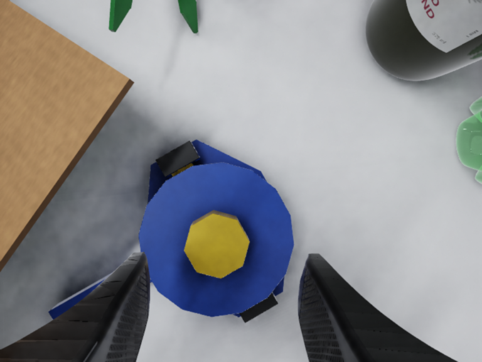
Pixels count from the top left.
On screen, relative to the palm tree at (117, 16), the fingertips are lower.
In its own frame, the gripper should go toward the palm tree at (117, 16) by 4.4 cm to the left and 8.6 cm up.
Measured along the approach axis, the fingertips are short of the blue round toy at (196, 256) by 2.7 cm.
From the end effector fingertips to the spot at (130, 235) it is 10.0 cm.
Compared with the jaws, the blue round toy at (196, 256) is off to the left.
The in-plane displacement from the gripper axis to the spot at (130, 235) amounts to 5.5 cm to the left and 2.7 cm down.
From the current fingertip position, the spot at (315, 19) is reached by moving 5.3 cm to the right, 8.9 cm up and 12.1 cm forward.
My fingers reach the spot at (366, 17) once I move 8.2 cm to the right, 9.0 cm up and 11.8 cm forward.
